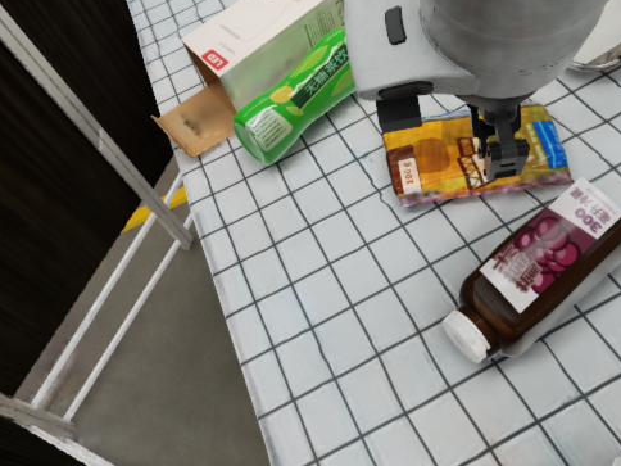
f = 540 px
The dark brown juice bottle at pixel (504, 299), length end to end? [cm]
14.1 centimetres
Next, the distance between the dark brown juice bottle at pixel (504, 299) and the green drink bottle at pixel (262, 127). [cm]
28.2 centimetres
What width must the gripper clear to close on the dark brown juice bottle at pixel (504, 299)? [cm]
6.8 centimetres
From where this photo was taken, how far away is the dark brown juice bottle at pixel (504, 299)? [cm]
39.5 centimetres
